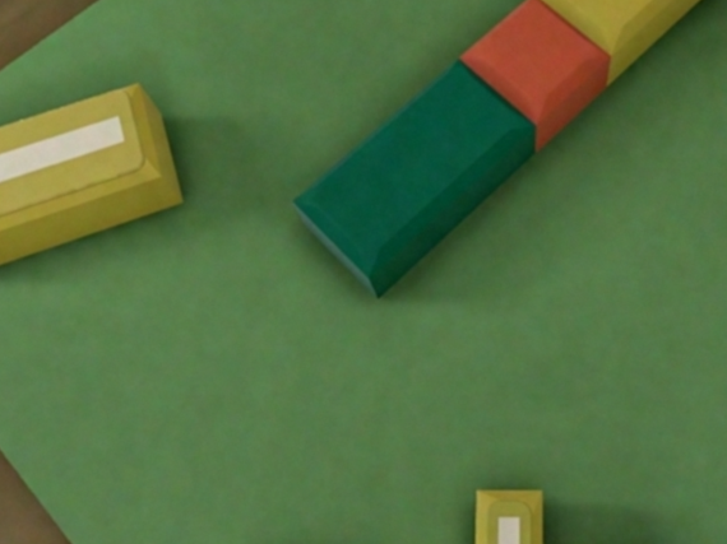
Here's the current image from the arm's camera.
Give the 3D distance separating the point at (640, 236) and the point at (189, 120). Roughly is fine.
0.07 m

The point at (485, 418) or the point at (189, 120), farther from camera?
the point at (189, 120)

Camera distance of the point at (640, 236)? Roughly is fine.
0.14 m

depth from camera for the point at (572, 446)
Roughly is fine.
0.13 m

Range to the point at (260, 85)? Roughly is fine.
0.15 m

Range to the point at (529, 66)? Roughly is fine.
0.14 m

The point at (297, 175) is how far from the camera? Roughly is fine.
0.15 m

